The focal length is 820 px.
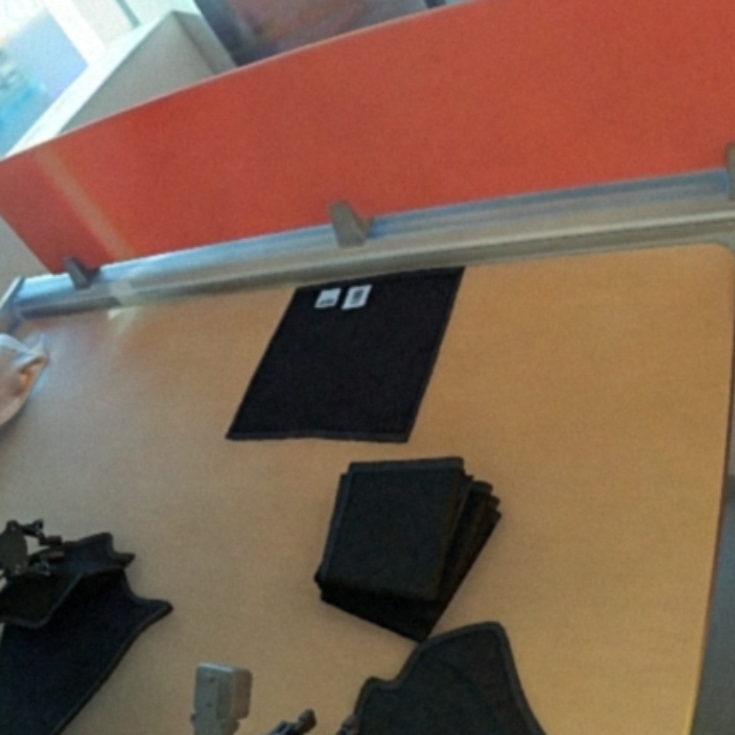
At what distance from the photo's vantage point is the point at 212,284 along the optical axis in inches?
57.28

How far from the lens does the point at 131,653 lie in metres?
0.994

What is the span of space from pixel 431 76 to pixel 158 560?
0.748m

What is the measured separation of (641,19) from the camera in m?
0.842

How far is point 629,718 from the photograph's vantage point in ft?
2.218

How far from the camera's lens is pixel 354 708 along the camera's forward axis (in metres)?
0.798

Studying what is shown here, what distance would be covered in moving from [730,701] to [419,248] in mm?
967

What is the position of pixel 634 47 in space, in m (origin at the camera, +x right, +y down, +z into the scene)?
(0.316, -0.375, 0.874)

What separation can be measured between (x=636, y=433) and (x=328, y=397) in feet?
1.454

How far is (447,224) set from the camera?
1.192 metres

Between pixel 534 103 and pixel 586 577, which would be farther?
pixel 534 103

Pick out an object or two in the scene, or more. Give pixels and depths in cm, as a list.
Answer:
- folded black towel (376, 555): 84.6 cm
- black cloth (368, 363): 114.8 cm

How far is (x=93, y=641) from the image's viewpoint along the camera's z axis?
3.368 feet

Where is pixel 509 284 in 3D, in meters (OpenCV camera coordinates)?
(0.199, -0.116, 1.128)

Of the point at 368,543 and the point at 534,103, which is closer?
the point at 368,543

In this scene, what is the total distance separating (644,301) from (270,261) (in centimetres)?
64.5

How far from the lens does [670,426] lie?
0.860 meters
